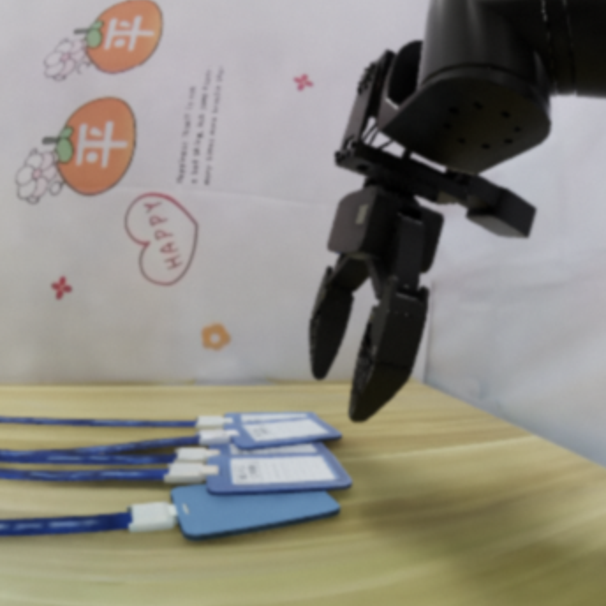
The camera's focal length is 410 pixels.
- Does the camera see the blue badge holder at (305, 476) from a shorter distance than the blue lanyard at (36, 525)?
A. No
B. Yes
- A
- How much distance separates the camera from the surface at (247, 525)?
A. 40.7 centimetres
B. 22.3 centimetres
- B
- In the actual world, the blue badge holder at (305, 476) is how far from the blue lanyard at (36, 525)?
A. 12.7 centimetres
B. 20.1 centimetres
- B
